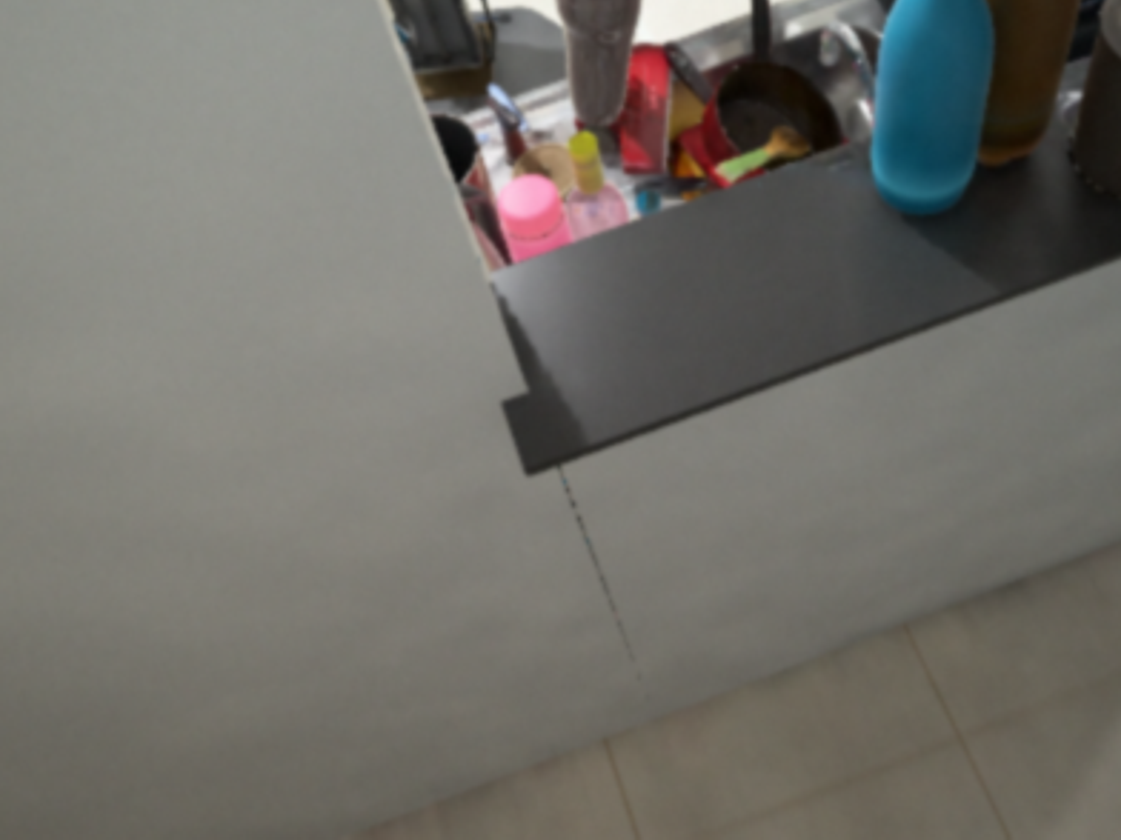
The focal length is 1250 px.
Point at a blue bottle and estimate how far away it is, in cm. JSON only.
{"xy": [950, 101], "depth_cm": 112.3}
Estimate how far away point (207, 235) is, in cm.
92.1
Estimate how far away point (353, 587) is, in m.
1.452
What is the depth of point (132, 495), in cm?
115.9
